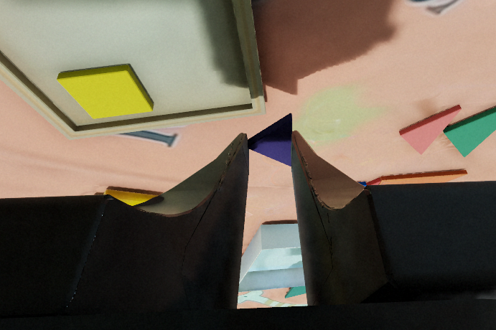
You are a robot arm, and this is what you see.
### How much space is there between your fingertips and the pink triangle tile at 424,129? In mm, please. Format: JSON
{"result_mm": 144}

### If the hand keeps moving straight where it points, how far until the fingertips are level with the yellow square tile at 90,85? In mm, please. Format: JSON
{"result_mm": 19}

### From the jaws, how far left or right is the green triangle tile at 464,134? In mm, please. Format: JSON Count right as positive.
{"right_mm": 146}

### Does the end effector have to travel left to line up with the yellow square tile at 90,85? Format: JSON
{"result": true}

